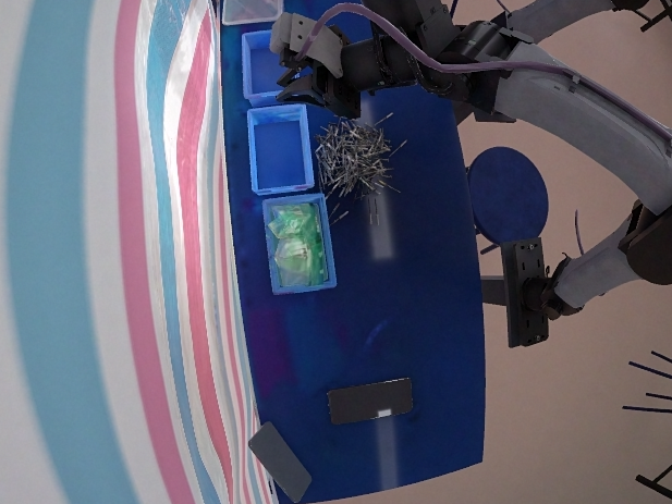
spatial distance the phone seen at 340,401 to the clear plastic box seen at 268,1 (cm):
80.8
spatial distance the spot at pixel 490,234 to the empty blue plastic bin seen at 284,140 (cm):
65.2
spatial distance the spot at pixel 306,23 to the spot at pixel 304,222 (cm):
29.7
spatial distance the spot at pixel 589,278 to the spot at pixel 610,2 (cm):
40.0
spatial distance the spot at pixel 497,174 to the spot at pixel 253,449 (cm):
93.8
